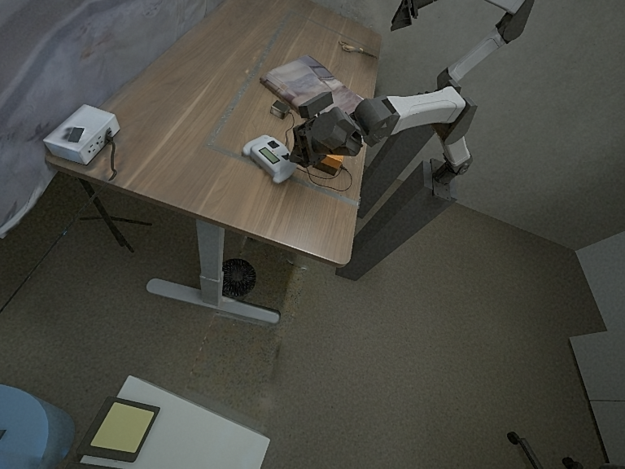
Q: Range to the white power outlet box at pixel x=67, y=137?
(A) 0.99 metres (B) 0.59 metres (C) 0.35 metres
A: (B) 0.59 metres
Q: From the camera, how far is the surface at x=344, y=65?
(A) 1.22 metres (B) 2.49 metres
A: (A) 1.22 metres
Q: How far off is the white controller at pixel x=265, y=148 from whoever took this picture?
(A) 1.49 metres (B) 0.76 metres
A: (B) 0.76 metres
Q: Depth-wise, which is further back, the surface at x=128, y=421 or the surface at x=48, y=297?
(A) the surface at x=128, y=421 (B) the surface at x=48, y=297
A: (B) the surface at x=48, y=297
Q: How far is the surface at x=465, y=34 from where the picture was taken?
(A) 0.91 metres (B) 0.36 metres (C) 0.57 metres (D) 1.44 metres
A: (D) 1.44 metres
